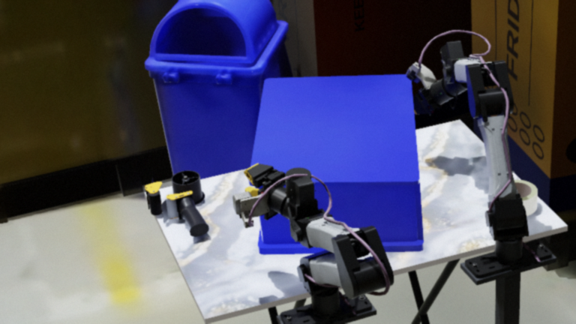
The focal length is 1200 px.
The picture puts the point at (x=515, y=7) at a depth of 13 ft.
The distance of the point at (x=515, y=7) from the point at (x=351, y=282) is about 6 ft.
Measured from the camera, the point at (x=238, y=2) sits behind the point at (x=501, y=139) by 4 ft.
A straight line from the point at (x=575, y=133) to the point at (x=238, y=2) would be 4 ft long.
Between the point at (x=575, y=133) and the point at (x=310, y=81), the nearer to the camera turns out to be the point at (x=310, y=81).
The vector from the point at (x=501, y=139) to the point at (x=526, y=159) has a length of 4 ft.
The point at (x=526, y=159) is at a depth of 13 ft.
